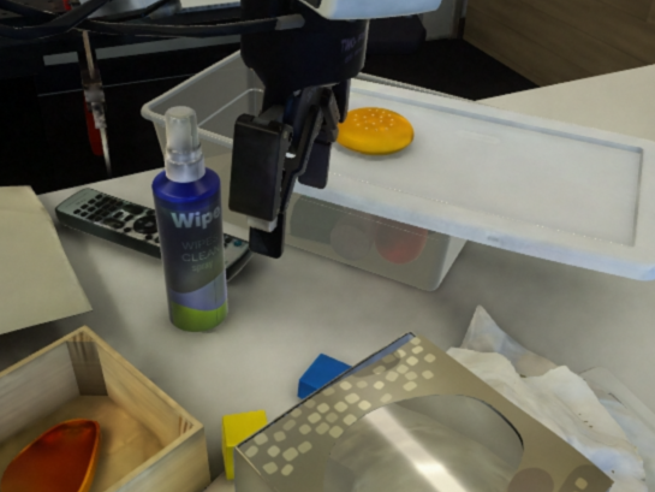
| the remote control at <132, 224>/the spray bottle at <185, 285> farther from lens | remote control |
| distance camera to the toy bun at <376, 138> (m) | 0.607 |
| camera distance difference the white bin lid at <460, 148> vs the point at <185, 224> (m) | 0.101 |
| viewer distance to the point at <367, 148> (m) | 0.606 |
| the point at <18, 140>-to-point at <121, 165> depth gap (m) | 1.395 |
